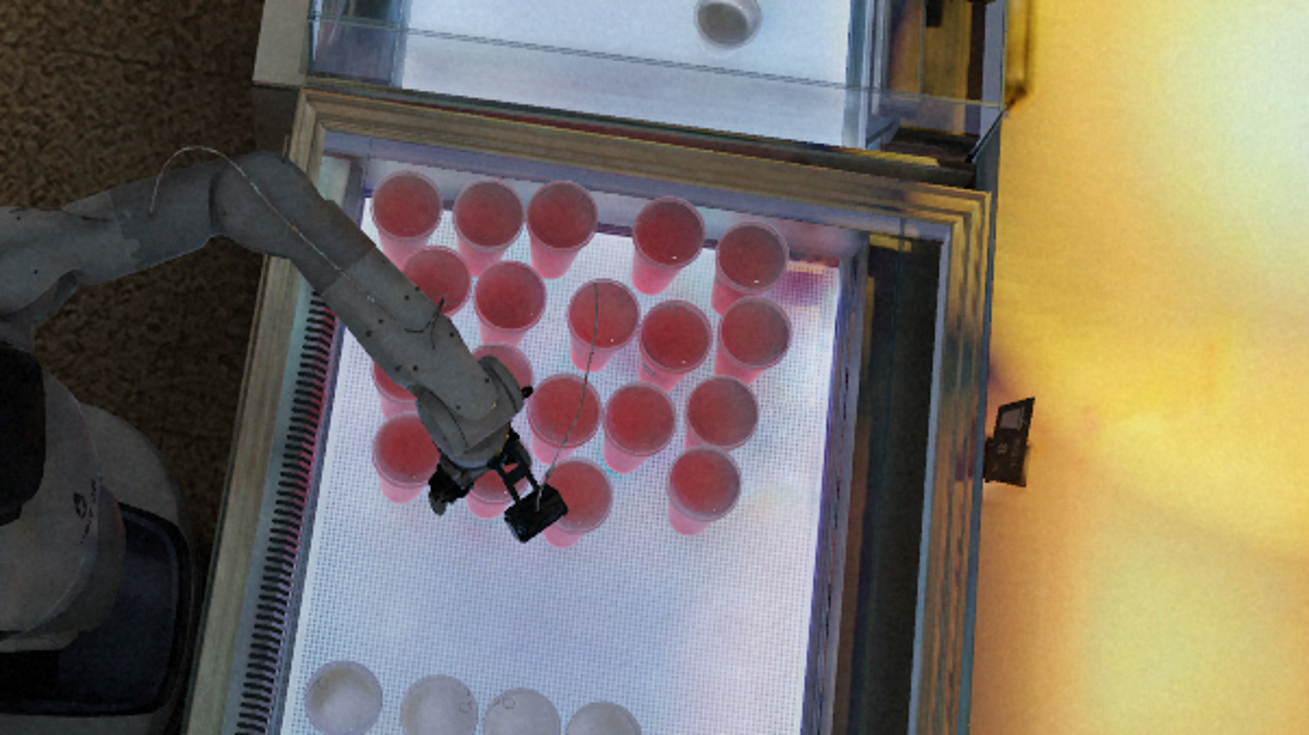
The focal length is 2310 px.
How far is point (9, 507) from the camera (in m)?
2.078
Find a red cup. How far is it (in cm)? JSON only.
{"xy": [720, 405], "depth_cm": 279.8}
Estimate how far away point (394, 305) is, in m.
2.452
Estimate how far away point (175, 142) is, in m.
3.693
